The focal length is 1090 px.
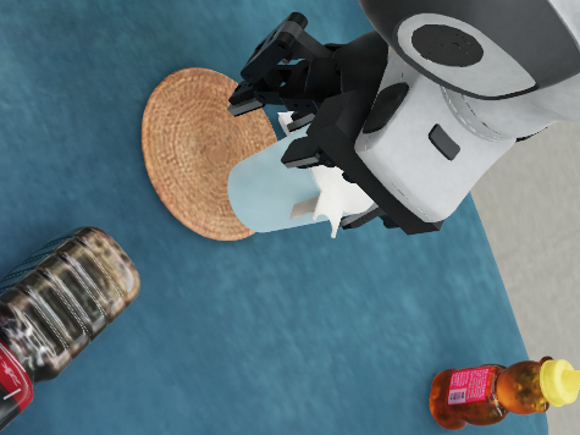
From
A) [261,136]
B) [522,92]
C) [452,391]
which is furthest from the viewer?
[452,391]

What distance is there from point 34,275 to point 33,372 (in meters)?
0.065

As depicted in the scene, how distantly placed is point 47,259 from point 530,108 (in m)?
0.357

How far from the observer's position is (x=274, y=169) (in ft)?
2.752

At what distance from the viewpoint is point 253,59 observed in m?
0.674

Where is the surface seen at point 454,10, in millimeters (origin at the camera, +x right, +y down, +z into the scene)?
(69, -86, 456)

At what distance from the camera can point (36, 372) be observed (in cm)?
71.6

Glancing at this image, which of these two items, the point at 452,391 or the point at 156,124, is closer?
the point at 156,124

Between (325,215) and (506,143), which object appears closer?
(506,143)

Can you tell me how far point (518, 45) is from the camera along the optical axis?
0.468 meters

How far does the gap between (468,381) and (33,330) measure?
1.594 feet

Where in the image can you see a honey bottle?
(451, 400)

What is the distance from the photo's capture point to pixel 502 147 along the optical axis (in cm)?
59.0

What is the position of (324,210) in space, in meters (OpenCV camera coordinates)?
(0.025, -0.005, 0.803)

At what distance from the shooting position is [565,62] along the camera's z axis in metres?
0.485

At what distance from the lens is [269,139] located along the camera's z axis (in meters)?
0.997

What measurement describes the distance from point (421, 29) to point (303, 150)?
0.909 ft

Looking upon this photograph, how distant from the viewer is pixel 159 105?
91.5 cm
